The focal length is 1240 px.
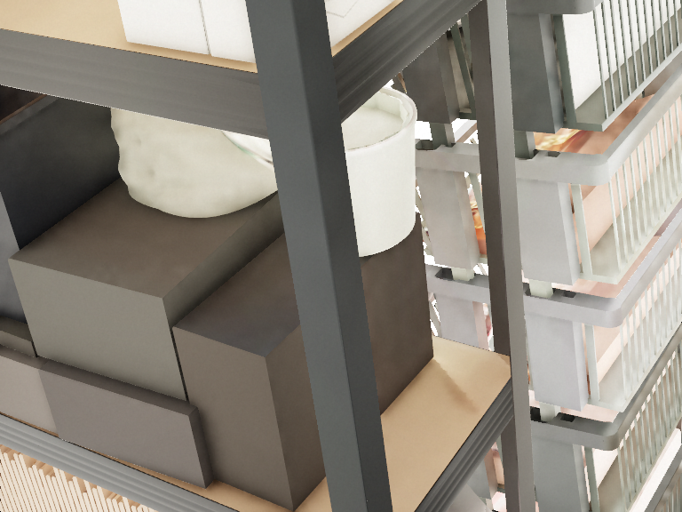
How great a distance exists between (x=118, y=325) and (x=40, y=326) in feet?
0.359

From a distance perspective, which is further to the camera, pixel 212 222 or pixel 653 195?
pixel 653 195

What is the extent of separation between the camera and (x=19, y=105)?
1.229 m

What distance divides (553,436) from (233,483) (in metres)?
0.555

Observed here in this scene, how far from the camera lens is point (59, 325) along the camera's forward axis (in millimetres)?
1174

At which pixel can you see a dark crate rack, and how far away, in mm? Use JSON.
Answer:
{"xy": [554, 261], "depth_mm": 1440}

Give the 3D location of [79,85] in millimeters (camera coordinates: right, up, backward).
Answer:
(-199, 130, -942)

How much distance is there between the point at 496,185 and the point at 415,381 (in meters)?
0.228

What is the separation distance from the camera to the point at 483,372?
1.266 m

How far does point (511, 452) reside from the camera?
4.468 ft

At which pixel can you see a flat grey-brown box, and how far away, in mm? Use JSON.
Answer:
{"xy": [165, 422], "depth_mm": 1141}

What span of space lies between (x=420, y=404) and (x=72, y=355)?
1.132 feet

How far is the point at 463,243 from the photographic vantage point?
1.505 metres

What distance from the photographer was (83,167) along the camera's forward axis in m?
1.216

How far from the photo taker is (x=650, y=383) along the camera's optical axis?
5.286 ft

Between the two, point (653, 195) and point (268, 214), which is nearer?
point (268, 214)

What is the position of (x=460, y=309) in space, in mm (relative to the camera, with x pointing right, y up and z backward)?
(151, -68, -1567)

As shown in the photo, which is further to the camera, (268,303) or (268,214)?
(268,214)

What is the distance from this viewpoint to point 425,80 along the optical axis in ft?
4.664
